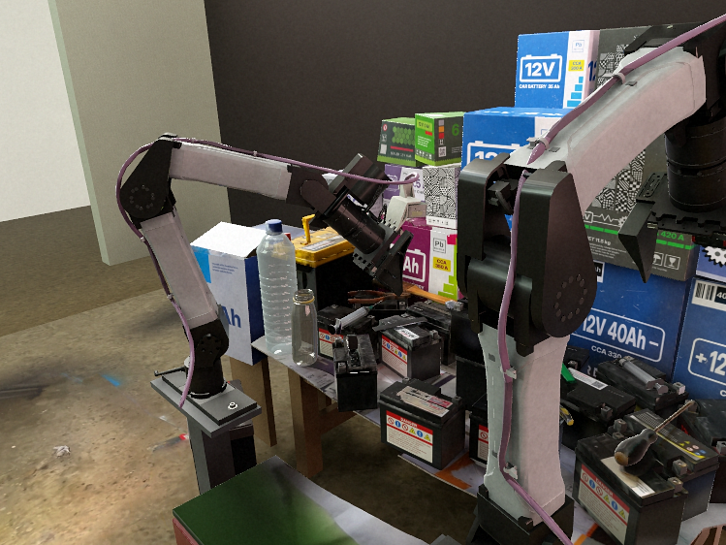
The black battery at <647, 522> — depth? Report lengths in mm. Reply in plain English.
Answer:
Maybe 651mm.
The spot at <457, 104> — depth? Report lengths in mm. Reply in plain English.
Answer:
Maybe 1909mm.
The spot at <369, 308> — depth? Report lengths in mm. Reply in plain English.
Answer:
Maybe 1130mm.
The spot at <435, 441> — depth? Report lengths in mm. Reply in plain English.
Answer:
Maybe 810mm.
